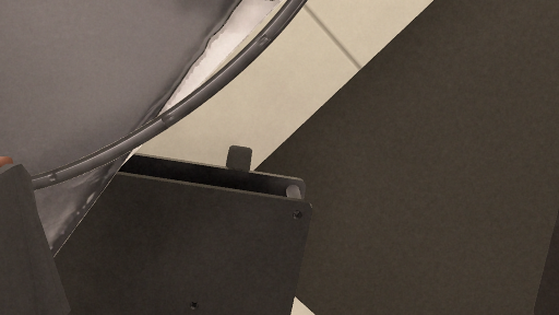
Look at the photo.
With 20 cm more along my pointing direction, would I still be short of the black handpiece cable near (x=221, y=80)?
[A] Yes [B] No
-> [B] No
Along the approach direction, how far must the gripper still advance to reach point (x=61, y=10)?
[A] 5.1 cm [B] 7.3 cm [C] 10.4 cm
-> [C] 10.4 cm
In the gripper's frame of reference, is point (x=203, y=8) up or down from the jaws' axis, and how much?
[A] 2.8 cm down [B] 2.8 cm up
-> [B] 2.8 cm up
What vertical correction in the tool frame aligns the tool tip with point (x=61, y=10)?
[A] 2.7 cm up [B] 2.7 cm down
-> [A] 2.7 cm up
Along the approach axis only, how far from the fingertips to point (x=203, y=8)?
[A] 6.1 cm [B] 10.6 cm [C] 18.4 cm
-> [B] 10.6 cm
